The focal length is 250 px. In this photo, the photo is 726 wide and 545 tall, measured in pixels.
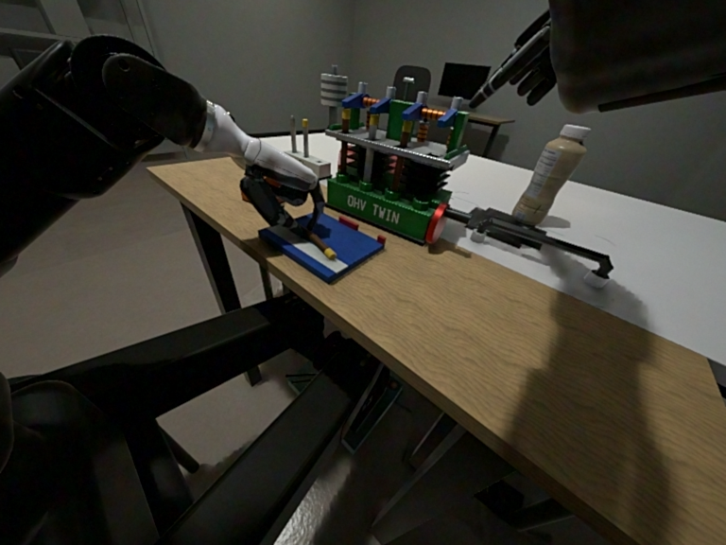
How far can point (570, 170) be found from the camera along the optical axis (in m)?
0.45

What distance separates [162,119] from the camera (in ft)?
0.70

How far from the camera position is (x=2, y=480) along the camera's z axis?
0.591 feet

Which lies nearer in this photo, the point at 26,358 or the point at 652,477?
the point at 652,477

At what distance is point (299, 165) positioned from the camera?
308mm

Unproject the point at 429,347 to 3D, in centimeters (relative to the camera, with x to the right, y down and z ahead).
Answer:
(6.9, 7.8, 25.5)

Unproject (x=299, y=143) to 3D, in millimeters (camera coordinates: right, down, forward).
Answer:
(-225, -455, 868)

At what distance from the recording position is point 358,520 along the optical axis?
27.16 inches

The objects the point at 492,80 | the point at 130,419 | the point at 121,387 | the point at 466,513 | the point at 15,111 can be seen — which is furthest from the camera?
the point at 466,513

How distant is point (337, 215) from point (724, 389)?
59.6 centimetres

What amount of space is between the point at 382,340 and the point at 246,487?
250 millimetres

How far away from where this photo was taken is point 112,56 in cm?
18.3

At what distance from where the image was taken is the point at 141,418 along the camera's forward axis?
0.42 m

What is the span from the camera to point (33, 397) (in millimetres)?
264

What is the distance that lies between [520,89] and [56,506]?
2.201 feet

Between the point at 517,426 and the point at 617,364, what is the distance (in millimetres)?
160

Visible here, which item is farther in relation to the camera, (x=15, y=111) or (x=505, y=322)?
(x=505, y=322)
